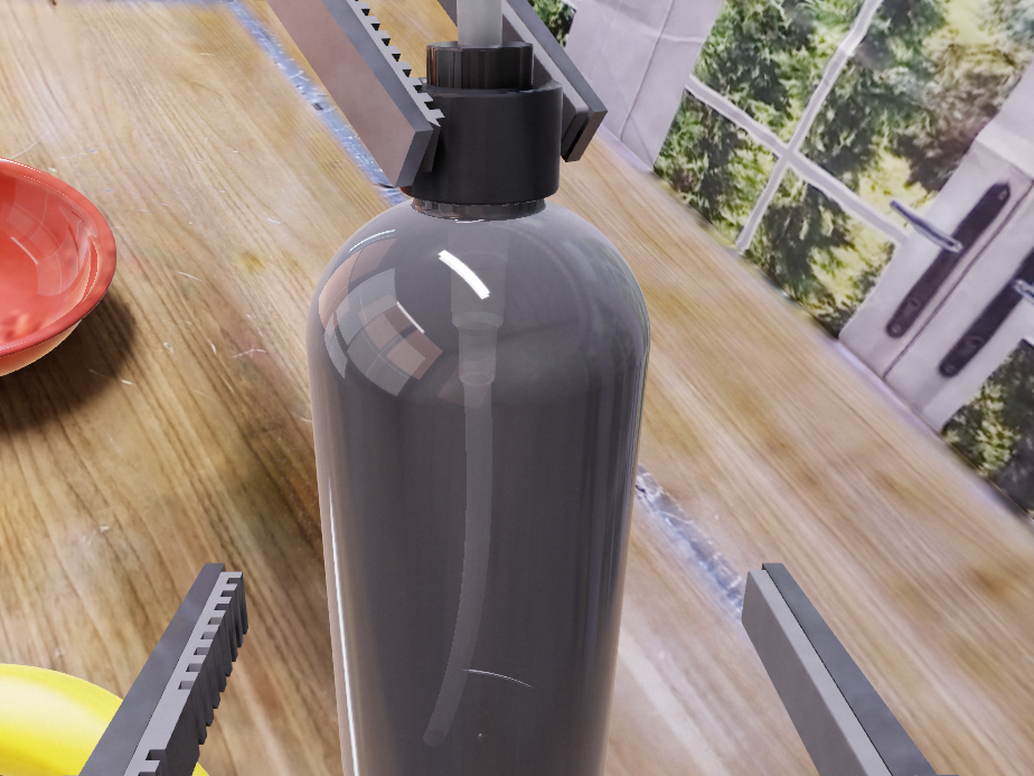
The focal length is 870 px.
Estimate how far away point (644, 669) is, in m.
0.428
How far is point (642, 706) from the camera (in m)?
0.413
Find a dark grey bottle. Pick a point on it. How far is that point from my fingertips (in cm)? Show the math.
Where the fingertips would meet: pixel (493, 594), depth ≈ 16.0 cm
Dark grey bottle: pixel (513, 316), depth ≈ 14.6 cm
Forward = object depth - fingertip depth = 14.6 - 16.0 = -1.4 cm
Right of the fingertips ≈ 0.3 cm
Down from the fingertips ≈ -5.0 cm
Distance = √(forward² + right² + down²) = √((-1.4)² + 0.3² + (-5.0)²) = 5.2 cm
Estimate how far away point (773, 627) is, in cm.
14.5
